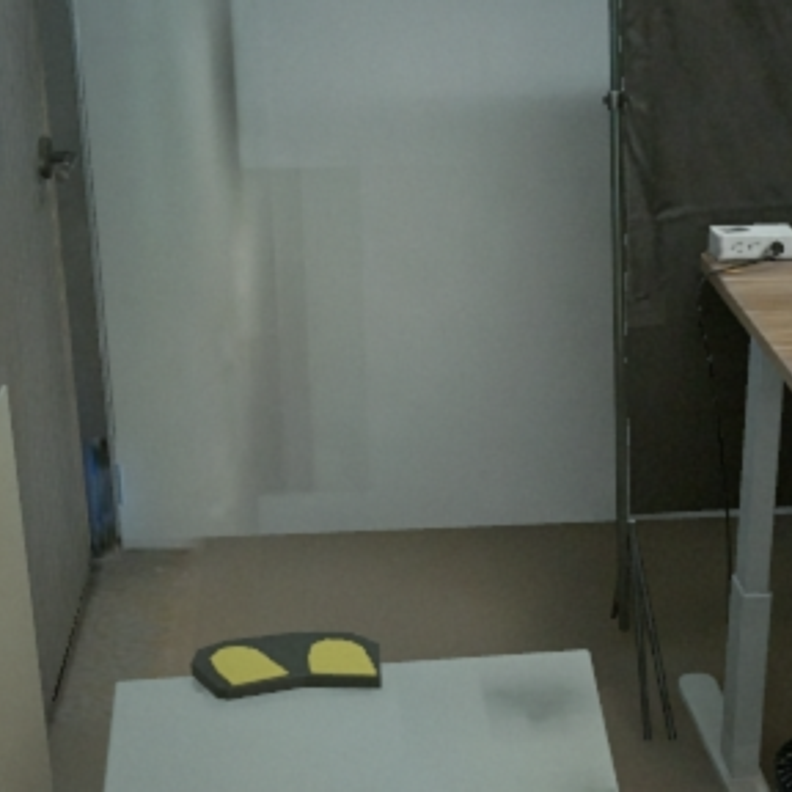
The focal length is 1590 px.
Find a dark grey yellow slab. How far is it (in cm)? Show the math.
Location: (306, 650)
Edge pixels: (192, 671), (379, 657)
Span in the image = √((379 - 192)² + (671 - 657)²) = 188 px
True span ≈ 29.4 cm
Depth = focal length · true span / span in the image = 1590 · 29.4 / 188 = 248.6 cm
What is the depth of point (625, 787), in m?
2.790
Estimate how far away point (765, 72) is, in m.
2.701
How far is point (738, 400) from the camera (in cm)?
290.3
